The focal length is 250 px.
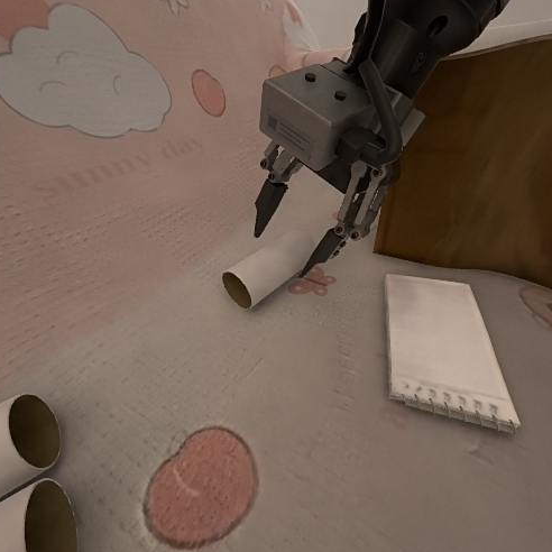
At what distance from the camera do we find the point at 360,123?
0.13m

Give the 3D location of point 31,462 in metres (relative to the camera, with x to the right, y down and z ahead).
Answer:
(-0.143, 0.109, 0.143)

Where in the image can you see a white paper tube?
(244,278)

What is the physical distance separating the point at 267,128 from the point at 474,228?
0.24 m

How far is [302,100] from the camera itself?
120 millimetres

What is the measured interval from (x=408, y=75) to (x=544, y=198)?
0.600 feet

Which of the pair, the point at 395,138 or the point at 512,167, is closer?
the point at 395,138

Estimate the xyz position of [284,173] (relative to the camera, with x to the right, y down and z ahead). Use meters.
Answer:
(0.006, -0.090, 0.224)

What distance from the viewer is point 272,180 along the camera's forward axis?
0.714 feet

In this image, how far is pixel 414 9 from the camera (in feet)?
0.41

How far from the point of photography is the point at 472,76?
20.3 centimetres

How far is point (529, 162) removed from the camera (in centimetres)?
21.5

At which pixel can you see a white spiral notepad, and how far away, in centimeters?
(447, 377), 17.2 centimeters

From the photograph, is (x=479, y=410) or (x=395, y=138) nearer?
(x=395, y=138)

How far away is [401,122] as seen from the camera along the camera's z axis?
15.8cm

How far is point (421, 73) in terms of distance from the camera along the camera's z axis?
5.71 inches

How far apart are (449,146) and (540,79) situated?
0.06 metres

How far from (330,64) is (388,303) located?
0.18 metres

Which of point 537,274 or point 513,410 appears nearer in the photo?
point 513,410
